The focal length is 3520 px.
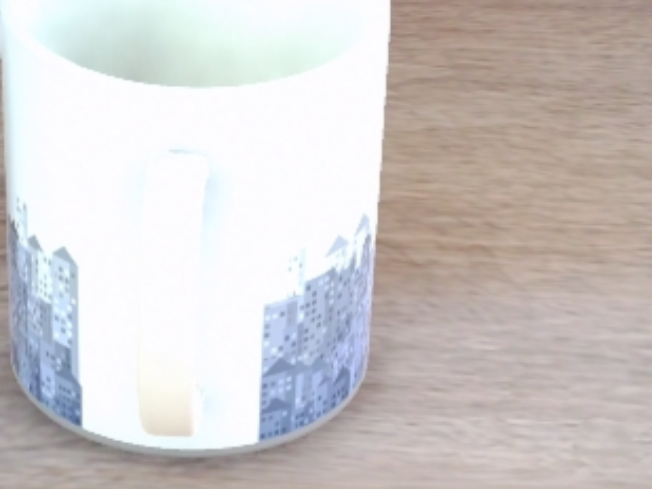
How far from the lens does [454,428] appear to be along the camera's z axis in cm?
91.3

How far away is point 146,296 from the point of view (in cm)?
82.4

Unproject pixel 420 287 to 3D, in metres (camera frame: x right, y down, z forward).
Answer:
(0.026, 0.012, 0.969)

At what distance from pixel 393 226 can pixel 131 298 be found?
0.143m

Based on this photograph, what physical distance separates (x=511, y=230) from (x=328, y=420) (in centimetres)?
11.1

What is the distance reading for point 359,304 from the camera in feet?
2.965

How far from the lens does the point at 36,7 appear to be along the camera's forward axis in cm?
89.8

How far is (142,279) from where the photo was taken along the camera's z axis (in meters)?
0.823

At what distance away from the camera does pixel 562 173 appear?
1022 mm

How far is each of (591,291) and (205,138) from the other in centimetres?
16.8

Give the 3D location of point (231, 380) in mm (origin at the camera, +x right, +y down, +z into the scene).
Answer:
(-24, 34, 883)

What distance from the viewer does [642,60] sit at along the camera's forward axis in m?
1.079

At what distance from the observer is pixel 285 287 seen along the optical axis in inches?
34.41

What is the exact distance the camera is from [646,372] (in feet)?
3.079

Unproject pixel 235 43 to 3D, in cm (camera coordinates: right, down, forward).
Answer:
(-2.4, -5.3, 93.3)
